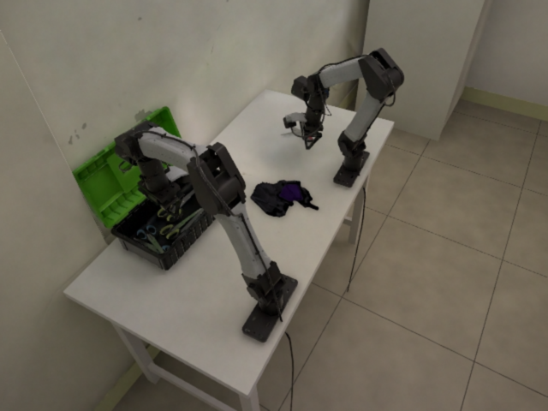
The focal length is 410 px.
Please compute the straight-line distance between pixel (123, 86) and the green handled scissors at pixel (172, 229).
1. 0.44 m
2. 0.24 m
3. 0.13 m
1
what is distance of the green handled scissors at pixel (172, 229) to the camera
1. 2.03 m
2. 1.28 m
2
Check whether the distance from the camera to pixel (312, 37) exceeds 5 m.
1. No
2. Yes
1
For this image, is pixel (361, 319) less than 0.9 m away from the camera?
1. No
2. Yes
1
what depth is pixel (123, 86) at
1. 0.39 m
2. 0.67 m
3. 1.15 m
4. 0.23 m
3
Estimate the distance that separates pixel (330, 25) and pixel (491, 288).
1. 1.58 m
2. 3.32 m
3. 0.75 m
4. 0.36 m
1
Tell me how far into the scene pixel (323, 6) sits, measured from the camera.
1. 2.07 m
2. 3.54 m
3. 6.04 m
1
